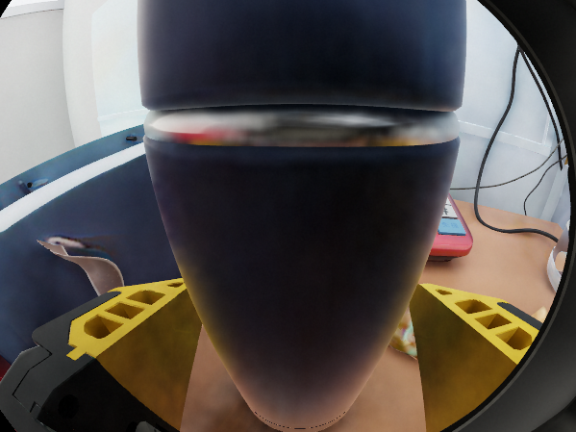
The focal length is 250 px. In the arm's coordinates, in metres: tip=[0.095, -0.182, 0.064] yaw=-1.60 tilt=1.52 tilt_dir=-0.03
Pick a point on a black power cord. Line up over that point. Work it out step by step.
Black power cord: pixel (475, 196)
Spot straight below the gripper: (305, 354)
Gap right in the image: about 0.246 m
Gap up in the image: about 0.213 m
Image right, in the arm's axes = (cos(yaw), sin(yaw)) = (cos(-1.60), sin(-1.60)) = (-0.029, -1.000)
Image up, in the arm's axes = (-sin(yaw), cos(yaw)) = (1.000, -0.029)
Move = gap right * image right + gap up * image up = 0.246 * (-0.029, -1.000) + 0.213 * (1.000, -0.029) = (0.206, -0.252) m
New position = tip + move = (0.095, -0.182) + (0.206, -0.252) = (0.301, -0.434) m
Length of the move = sqrt(0.206^2 + (-0.252)^2) = 0.325 m
Lined up already (within 0.02 m)? 0.325 >= 0.02, so no
